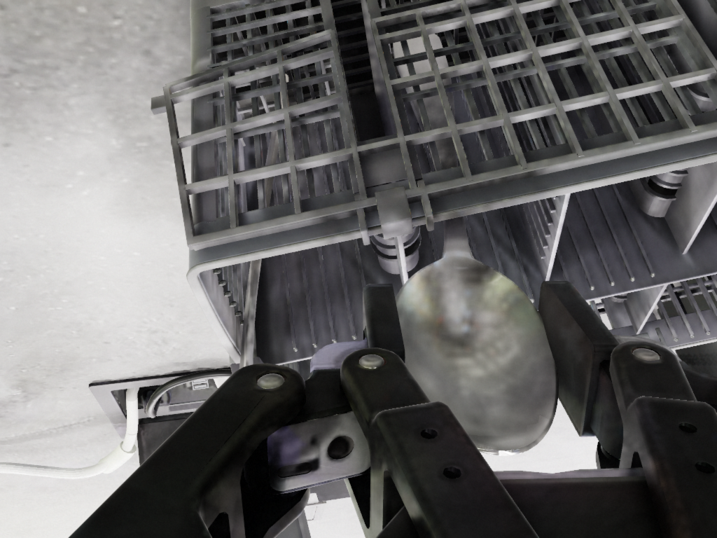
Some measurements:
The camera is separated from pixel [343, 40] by 10.7 inches.
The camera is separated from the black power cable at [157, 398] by 20.6 inches.
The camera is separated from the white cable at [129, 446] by 22.8 inches.
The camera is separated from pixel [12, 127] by 11.1 inches.
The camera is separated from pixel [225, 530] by 4.0 inches.
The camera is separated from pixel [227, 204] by 9.4 inches.
